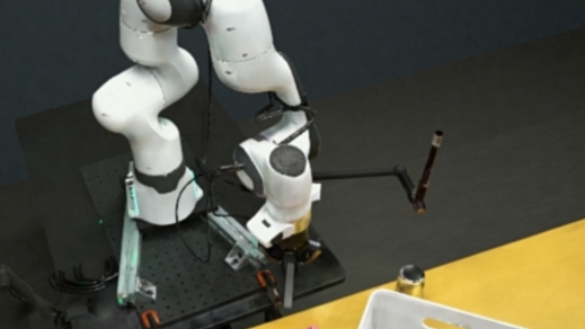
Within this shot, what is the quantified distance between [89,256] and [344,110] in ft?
6.290

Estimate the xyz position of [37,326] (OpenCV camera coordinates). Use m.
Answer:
(-0.895, 0.571, 2.305)

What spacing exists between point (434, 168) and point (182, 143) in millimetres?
1393

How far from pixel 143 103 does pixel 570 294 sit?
96.4cm

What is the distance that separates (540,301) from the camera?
4.900 feet

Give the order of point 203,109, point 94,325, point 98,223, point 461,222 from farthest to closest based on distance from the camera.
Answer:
point 461,222, point 203,109, point 98,223, point 94,325

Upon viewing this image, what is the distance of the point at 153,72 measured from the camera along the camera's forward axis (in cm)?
136.7

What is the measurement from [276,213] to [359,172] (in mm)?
320

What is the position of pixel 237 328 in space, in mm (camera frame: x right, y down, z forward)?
(-190, 557, 2317)

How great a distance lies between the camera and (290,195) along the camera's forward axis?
1.273 metres

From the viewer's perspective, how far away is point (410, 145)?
3.082 metres

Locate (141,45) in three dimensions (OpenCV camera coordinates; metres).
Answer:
(-0.283, -0.223, 1.253)

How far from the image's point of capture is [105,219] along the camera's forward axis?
165.9 centimetres

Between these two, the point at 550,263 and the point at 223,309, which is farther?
the point at 550,263

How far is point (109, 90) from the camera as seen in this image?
4.329ft

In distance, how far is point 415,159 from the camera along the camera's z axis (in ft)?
9.877

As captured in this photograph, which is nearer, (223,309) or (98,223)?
(223,309)

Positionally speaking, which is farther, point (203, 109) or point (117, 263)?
point (203, 109)

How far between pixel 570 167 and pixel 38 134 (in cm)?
212.7

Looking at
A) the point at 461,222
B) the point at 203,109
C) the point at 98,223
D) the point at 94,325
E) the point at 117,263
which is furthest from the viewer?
the point at 461,222

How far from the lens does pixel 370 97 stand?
3374 millimetres

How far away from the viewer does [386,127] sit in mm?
3185

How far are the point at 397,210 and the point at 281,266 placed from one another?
133.5 centimetres
